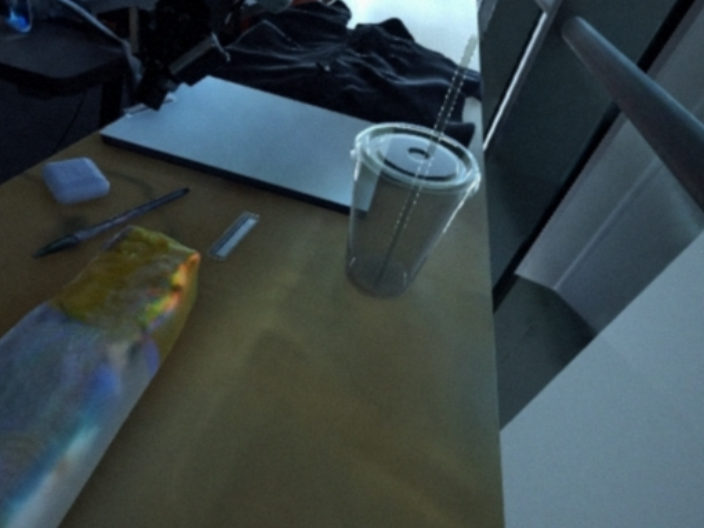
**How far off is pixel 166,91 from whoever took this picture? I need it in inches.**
18

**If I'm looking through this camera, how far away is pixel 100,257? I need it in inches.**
10

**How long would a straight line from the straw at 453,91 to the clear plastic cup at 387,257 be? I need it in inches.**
5

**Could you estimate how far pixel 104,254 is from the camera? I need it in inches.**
10

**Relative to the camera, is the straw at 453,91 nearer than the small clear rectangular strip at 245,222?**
yes

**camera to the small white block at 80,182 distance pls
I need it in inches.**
14

